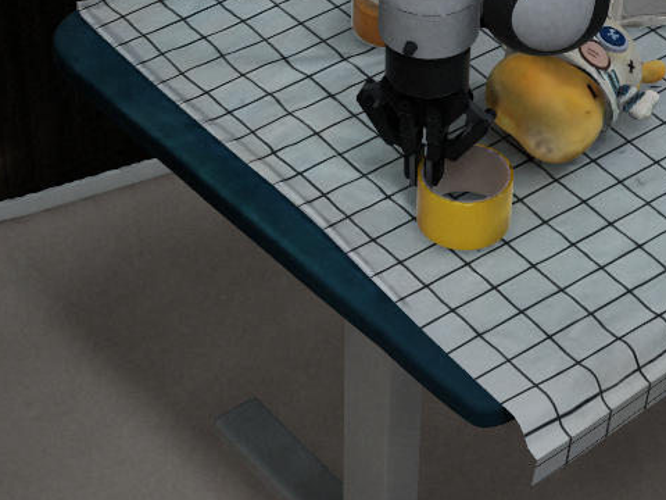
straight-line distance the point at (x=347, y=377) to the yellow tape roll near (x=486, y=181): 1.5 feet
straight-line distance the point at (x=303, y=36) to the point at (x=49, y=4): 2.4 feet
straight-line distance the point at (x=521, y=90) to the point at (x=469, y=17): 0.7 feet
straight-line distance the point at (x=408, y=289) to the point at (x=598, y=267): 0.6 feet
the point at (x=521, y=90) compared to the point at (x=347, y=377), nearer: The point at (x=521, y=90)
distance from camera to the yellow tape roll near (x=486, y=181): 6.5 feet
the point at (x=598, y=267) z-depth: 6.3 feet
